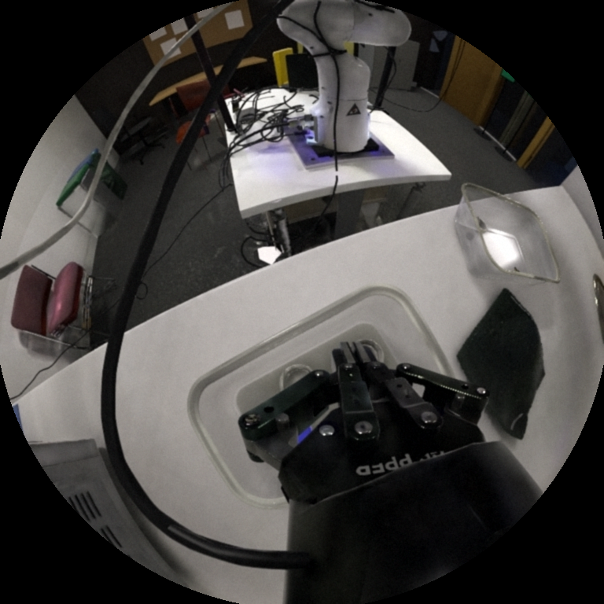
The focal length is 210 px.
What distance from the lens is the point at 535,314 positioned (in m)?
0.163

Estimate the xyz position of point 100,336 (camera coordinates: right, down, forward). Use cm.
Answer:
(-166.6, 28.9, 117.4)

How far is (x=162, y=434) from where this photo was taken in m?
0.162

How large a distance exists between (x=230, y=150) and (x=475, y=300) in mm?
647

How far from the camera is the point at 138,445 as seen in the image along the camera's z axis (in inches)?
6.16

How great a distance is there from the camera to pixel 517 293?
0.572 feet

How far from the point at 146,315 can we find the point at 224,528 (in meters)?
1.454

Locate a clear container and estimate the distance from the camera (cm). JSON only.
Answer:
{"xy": [536, 262], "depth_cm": 16.3}

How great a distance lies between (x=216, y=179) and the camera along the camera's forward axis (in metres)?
1.500

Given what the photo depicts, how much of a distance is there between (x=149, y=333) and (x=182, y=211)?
1.664m

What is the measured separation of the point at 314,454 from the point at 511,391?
0.782ft

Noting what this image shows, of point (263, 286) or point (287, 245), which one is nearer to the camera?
point (263, 286)

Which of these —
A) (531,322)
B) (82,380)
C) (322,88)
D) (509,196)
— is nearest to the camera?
(531,322)

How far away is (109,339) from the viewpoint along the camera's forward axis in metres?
0.045

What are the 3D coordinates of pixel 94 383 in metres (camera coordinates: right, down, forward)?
(-0.292, 0.115, 0.181)

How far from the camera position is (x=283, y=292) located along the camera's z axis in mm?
197

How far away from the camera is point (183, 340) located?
0.624ft

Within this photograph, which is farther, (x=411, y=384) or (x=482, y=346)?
(x=482, y=346)
